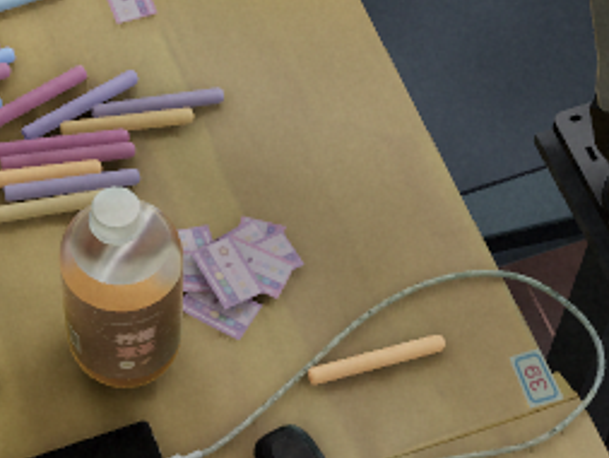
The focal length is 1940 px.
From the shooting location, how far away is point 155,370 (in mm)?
1434

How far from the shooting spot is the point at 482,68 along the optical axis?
2.00 metres

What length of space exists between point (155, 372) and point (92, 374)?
47 mm

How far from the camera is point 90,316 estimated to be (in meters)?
1.36

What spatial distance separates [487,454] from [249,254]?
24.4 centimetres

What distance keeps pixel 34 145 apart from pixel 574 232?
0.49 m

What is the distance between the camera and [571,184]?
155.8 cm

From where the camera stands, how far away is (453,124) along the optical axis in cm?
196.5

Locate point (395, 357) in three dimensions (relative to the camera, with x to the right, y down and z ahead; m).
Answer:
(0.070, 0.098, 1.475)

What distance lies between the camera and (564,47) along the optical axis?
79.71 inches

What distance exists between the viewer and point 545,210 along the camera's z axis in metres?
1.69

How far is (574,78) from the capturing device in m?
2.00

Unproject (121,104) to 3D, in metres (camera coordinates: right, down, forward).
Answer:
(-0.149, -0.101, 1.579)
